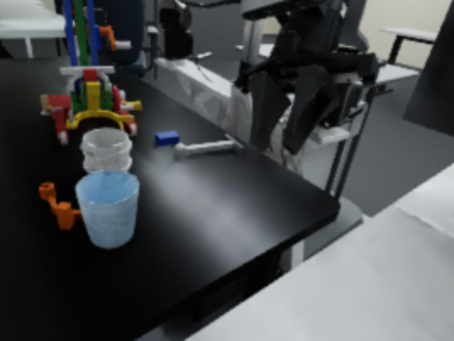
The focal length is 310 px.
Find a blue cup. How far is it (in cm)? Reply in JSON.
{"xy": [116, 209], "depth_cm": 37.0}
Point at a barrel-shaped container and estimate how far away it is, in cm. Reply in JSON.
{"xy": [117, 141], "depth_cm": 56.1}
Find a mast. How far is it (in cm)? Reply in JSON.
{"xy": [95, 34], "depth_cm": 68.0}
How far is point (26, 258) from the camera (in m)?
0.384
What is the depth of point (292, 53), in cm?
28.8
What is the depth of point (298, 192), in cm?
57.0
